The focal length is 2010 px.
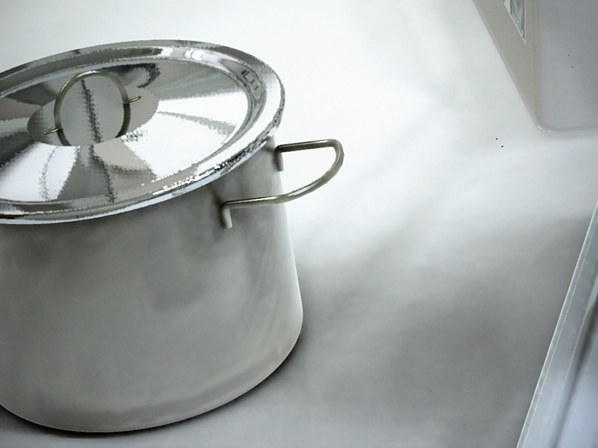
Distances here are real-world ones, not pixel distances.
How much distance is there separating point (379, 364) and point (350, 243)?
6.7 centimetres

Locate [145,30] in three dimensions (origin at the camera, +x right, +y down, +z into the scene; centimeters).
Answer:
(-5.7, -7.2, 74.8)

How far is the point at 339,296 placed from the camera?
558 millimetres

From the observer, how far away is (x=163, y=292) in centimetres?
49.3

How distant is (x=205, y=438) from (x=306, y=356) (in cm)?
4.2

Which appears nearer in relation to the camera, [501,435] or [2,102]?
[501,435]

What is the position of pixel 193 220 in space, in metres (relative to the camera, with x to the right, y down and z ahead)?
(-0.026, -0.001, 0.489)

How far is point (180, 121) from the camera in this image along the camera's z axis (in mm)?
508

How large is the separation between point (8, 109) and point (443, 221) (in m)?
0.135

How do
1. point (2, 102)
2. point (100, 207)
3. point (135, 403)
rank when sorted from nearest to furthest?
point (100, 207) → point (135, 403) → point (2, 102)

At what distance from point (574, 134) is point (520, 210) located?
49 mm

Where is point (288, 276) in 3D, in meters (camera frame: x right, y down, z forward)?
(-0.003, 0.014, 0.527)

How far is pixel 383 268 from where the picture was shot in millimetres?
568

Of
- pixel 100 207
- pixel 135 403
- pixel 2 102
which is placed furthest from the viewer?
pixel 2 102

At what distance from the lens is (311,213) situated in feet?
1.978

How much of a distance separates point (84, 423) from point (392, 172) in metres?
0.152

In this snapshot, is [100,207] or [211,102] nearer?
[100,207]

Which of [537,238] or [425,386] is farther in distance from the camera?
[537,238]

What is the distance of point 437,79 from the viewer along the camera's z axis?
0.673m

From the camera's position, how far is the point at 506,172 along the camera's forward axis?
23.95 inches

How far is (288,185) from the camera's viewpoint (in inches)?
24.45

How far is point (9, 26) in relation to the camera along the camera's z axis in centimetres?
77.0

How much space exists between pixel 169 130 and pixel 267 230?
3.6cm
